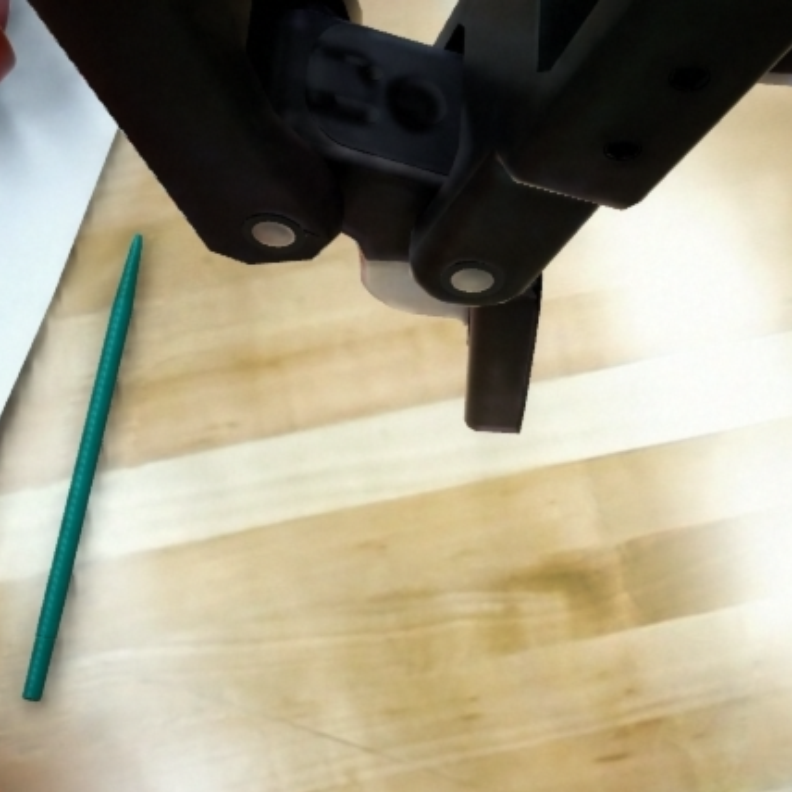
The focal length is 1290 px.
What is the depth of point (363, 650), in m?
0.37
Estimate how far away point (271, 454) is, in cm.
38.8
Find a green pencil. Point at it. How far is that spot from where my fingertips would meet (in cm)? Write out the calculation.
Where the fingertips would meet: at (710, 393), depth ≈ 17.1 cm
Green pencil: at (121, 313), depth ≈ 39.4 cm
Ahead = object depth - fingertip depth = 39.4 - 17.1 = 22.3 cm
Right of the fingertips ≈ -13.8 cm
Down from the fingertips ≈ -3.3 cm
Total distance = sqrt(ahead^2 + right^2 + down^2) = sqrt(22.3^2 + (-13.8)^2 + (-3.3)^2) = 26.4 cm
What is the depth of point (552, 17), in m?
0.10
